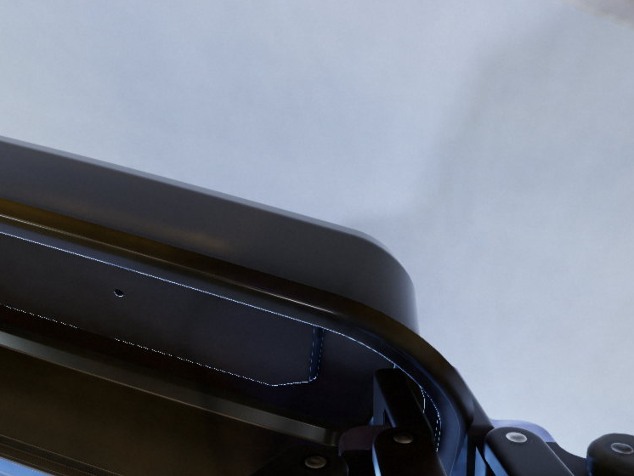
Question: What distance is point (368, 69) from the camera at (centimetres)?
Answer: It's roughly 18.9 centimetres from the lens.

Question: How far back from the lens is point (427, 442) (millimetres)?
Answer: I'd say 120 millimetres.

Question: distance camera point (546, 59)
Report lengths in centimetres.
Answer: 17.2 centimetres.

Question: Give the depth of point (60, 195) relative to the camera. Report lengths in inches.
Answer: Its depth is about 5.7 inches.

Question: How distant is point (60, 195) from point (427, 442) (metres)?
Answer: ~0.098 metres

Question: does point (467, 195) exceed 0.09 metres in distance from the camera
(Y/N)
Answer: Y

